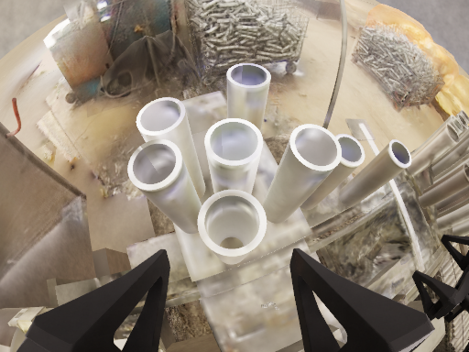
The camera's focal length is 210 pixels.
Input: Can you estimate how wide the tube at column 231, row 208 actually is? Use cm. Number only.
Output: 4.4
